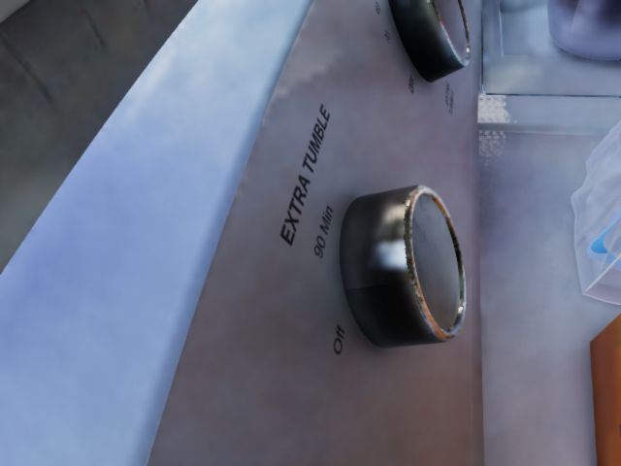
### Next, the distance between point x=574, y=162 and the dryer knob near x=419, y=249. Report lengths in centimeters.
~24.2 cm

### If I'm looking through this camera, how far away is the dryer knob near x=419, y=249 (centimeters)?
~11.0 cm

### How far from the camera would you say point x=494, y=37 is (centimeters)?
~38.8 cm

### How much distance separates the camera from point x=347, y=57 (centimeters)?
~14.3 cm

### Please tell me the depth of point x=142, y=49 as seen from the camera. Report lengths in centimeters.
~41.8 cm

